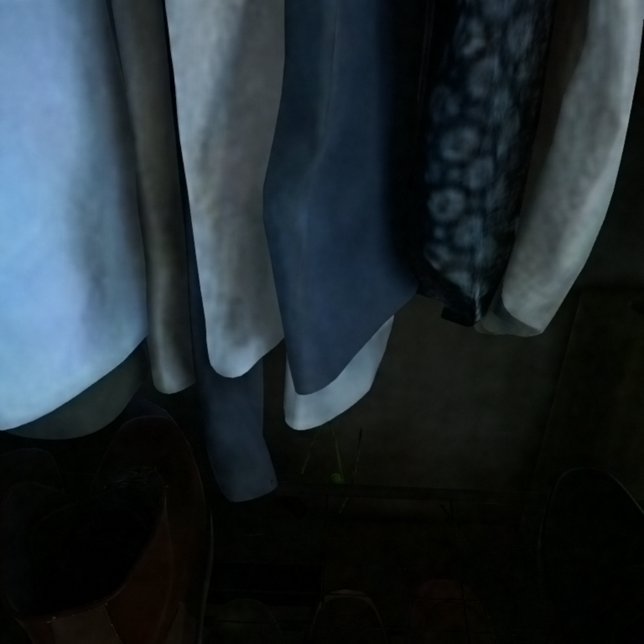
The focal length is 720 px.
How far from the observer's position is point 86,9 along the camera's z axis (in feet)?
0.71

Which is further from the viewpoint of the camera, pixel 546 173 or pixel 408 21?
pixel 546 173

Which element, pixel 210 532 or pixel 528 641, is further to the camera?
pixel 528 641

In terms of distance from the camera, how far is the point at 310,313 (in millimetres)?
206

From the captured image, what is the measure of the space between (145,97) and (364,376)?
13.2 centimetres

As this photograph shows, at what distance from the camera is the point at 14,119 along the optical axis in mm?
205

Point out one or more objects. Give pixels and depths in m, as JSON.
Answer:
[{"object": "shoe rack", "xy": [424, 493], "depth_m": 0.661}, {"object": "dark blue patterned shirt", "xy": [493, 118], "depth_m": 0.203}]

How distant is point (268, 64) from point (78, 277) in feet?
0.31

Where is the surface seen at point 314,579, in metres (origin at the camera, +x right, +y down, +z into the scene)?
(-0.011, 0.400, 1.120)

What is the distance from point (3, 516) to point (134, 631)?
9.4 centimetres

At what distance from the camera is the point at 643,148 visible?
0.74 metres

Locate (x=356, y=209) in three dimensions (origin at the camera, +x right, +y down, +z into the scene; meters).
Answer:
(0.010, -0.033, 0.215)

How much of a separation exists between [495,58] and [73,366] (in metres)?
0.17

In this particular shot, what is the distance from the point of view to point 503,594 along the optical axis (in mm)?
1008

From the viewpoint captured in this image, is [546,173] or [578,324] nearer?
[546,173]

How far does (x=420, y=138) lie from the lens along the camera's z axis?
208 mm

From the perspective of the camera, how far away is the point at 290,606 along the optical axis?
3.800ft

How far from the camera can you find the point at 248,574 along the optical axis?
43.88 inches
